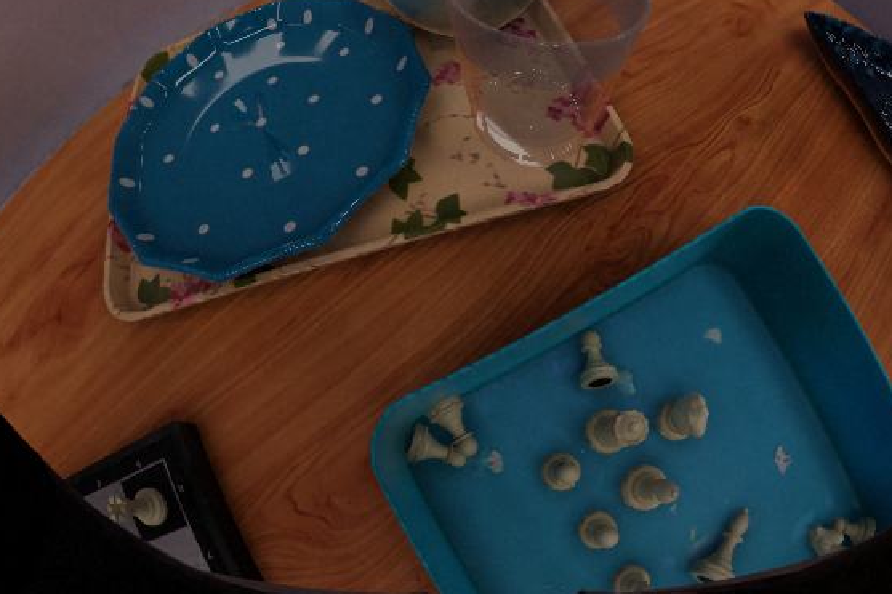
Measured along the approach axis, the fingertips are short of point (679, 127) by 0.193m.
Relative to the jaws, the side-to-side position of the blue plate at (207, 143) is 0.169m left.
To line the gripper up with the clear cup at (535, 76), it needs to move 0.015m right.
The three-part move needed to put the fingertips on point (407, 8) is 0.048m left, 0.189m up and 0.169m forward.
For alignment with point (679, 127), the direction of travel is right.
